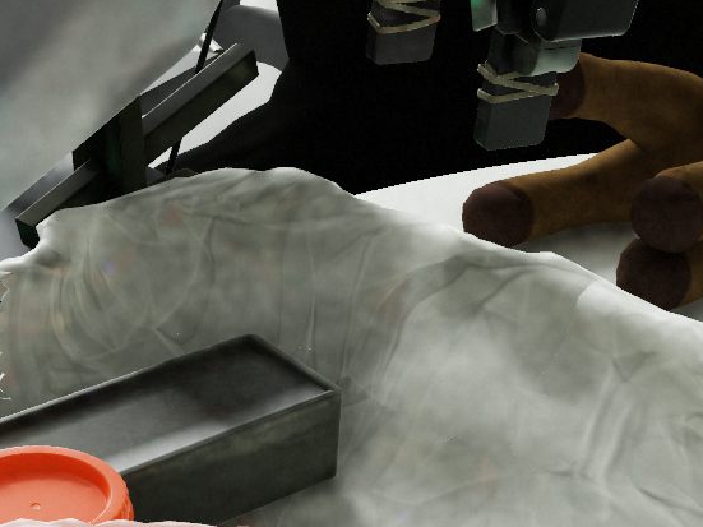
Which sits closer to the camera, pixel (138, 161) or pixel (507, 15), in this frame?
Pixel (507, 15).
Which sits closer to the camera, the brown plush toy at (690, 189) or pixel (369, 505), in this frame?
Pixel (369, 505).
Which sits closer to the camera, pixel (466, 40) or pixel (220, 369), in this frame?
Pixel (220, 369).
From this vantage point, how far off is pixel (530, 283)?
28 in.
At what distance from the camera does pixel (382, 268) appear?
29 in.
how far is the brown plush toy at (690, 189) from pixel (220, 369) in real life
8 in.
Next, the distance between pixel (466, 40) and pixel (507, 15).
30 in.
